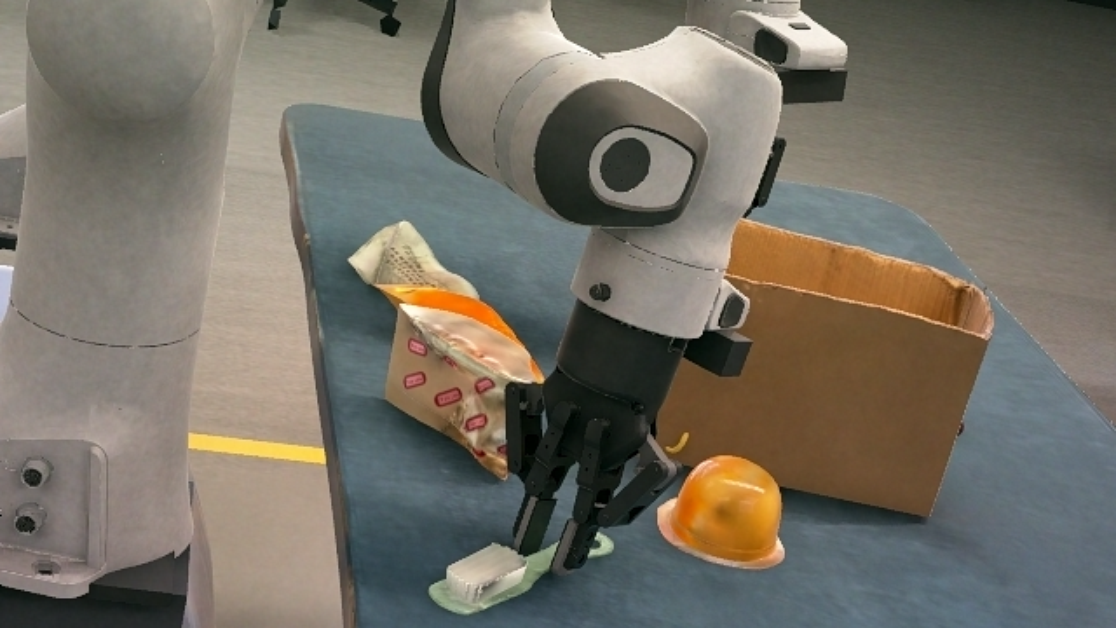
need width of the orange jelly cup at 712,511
0.09 m.
